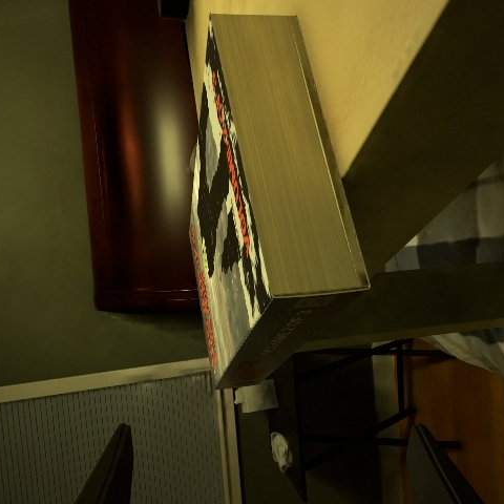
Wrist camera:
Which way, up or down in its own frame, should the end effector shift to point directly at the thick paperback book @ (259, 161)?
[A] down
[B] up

[B] up

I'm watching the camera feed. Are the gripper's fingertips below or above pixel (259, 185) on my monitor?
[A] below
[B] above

[A] below

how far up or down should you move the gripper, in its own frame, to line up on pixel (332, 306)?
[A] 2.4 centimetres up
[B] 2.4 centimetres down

[A] 2.4 centimetres up

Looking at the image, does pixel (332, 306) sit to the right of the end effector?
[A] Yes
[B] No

[A] Yes

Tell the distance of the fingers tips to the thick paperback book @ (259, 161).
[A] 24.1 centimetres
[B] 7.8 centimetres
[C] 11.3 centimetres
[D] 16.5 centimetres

[B] 7.8 centimetres

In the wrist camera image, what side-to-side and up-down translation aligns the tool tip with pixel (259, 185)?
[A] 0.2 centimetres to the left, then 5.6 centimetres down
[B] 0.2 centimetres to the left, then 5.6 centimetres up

[B] 0.2 centimetres to the left, then 5.6 centimetres up

